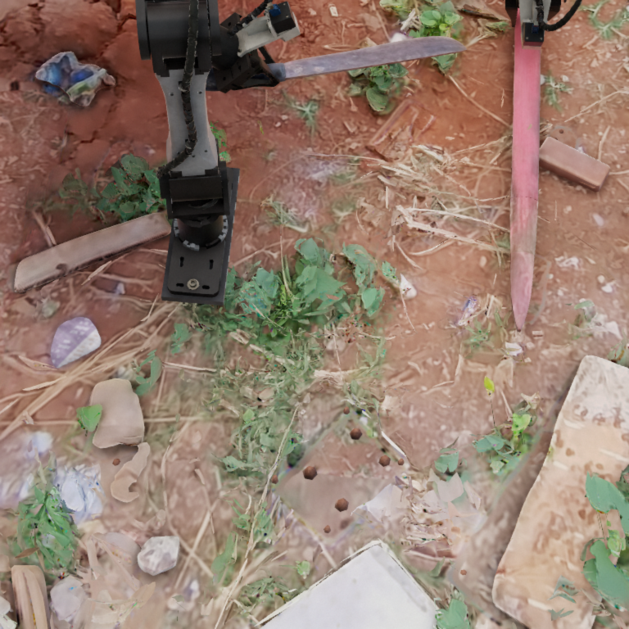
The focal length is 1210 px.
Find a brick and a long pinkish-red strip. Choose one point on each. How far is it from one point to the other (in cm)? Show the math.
Brick: pixel (591, 174), depth: about 183.3 cm
Long pinkish-red strip: pixel (525, 147), depth: about 184.2 cm
Difference in the image plane: about 10.7 cm
Depth difference = 184.2 - 183.3 = 0.9 cm
Distance = sqrt(difference in the image plane^2 + depth difference^2) = sqrt(10.7^2 + 0.9^2) = 10.7 cm
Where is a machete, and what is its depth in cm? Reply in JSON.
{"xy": [422, 52], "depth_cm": 183.1}
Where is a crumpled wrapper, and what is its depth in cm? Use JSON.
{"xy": [79, 90], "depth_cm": 189.2}
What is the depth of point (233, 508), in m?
1.628
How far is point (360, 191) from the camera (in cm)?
185.7
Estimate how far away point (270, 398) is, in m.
1.729
